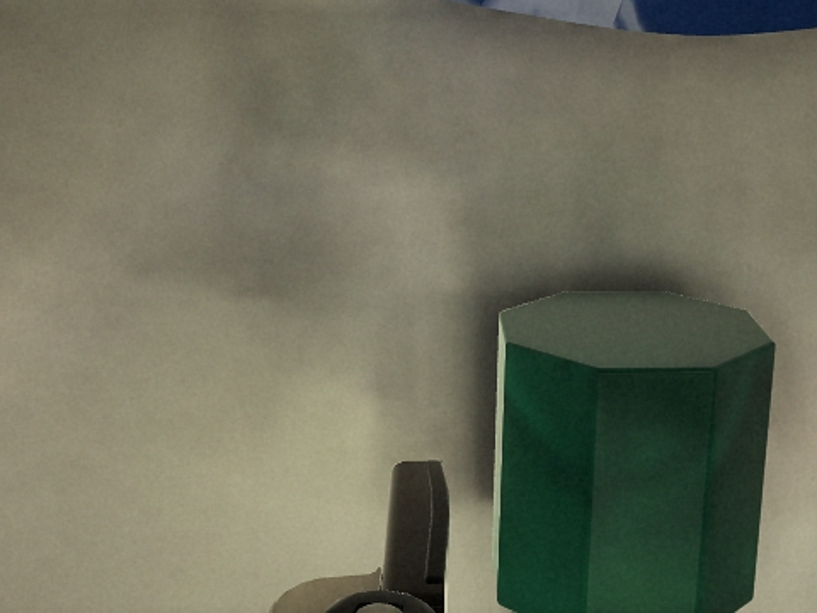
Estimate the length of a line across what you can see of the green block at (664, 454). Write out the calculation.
Real span ≈ 3.7 cm
Endpoints: (495, 449), (765, 457)
Span in pixels = √((765 − 495)² + (457 − 449)²) = 270 px
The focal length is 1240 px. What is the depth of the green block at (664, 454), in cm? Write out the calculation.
Distance = focal length × real span / span in pixels = 1240 × 3.7 / 270 = 17.0 cm
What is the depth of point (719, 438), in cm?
16.2
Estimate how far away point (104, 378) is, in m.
0.20
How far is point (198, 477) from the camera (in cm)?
20.0
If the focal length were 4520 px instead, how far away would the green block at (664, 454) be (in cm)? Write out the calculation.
Distance = focal length × real span / span in pixels = 4520 × 3.7 / 270 = 61.9 cm
